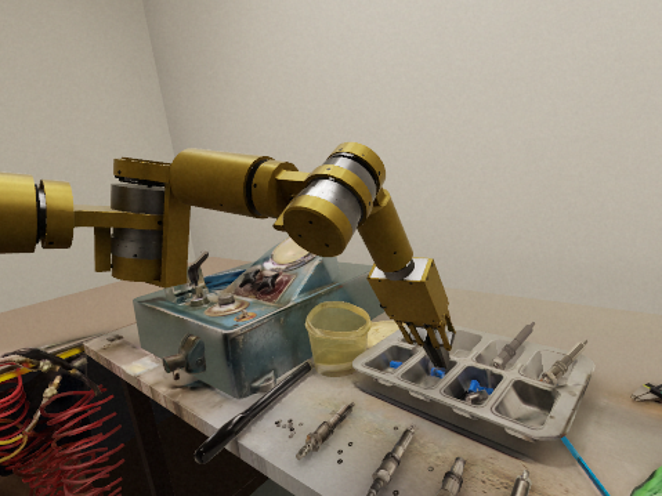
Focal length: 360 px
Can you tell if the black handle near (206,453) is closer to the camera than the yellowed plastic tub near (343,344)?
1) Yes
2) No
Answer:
1) Yes
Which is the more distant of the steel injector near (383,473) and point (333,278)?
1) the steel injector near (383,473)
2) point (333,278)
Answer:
2) point (333,278)
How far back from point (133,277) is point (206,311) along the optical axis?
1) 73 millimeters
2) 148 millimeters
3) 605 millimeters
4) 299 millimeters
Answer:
4) 299 millimeters
